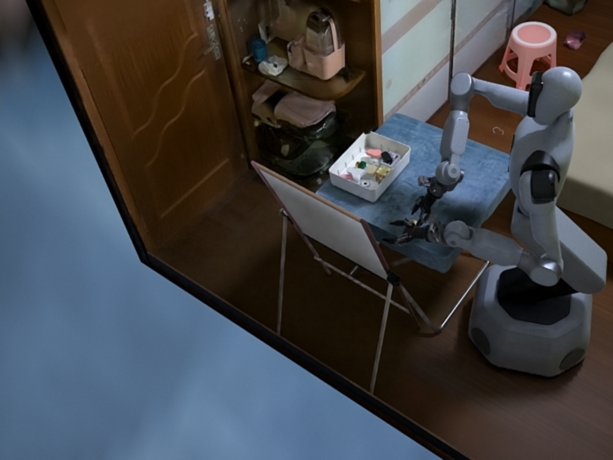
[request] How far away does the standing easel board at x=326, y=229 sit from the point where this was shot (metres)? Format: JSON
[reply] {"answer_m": 2.95}
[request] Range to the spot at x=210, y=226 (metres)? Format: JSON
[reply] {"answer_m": 4.16}
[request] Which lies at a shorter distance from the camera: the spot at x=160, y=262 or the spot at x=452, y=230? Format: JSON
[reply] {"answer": "spot at x=452, y=230"}
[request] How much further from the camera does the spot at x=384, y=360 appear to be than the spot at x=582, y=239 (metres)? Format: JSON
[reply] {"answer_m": 0.49}
